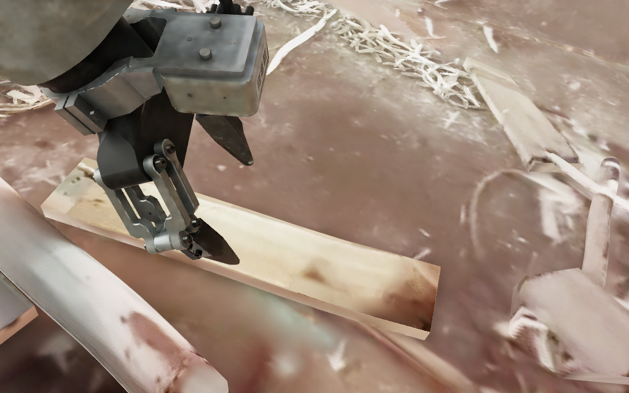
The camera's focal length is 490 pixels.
**Question:** From the camera, how far is point (447, 72)? Tell me briefly.
**Answer:** The depth is 58.6 cm.

**Question:** Give the depth of the single wood shaving near (296, 42) relative to the camera. Tell me briefly.
**Answer:** Maybe 59.2 cm.

**Question:** From where this photo was taken, how far away is point (148, 150)? Tell me briefly.
**Answer:** Its depth is about 24.2 cm.

